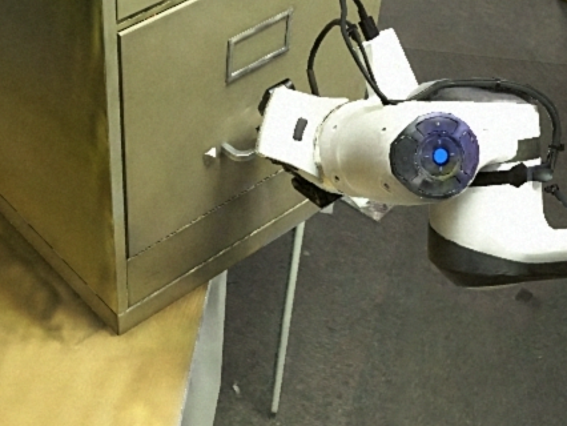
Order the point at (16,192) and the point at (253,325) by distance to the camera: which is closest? It looks like the point at (16,192) is nearer.
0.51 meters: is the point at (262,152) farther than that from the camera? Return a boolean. True
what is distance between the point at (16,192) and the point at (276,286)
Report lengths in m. It's about 1.25 meters.
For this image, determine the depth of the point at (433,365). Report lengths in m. Its depth is about 2.34 meters.
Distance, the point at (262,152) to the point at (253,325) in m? My estimate is 1.47 meters.
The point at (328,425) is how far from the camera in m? Somewhere near 2.21 meters.
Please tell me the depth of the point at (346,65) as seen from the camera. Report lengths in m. Around 1.22 meters.
